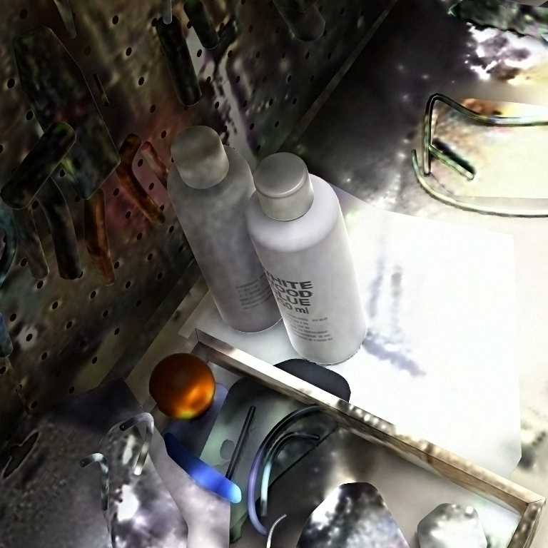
From the look of it, the orange ball at <178, 382> is 622 millimetres from the camera.
The distance from point <430, 284> to the white glue bottle at <294, 270> is 153 millimetres.
Relative to the camera, the white glue bottle at <294, 270> sits at a depth of 556 millimetres.
The camera's distance to point <389, 287> comes out to 682 millimetres.
Relative to the camera, point <502, 175> sits at a depth of 702 millimetres.
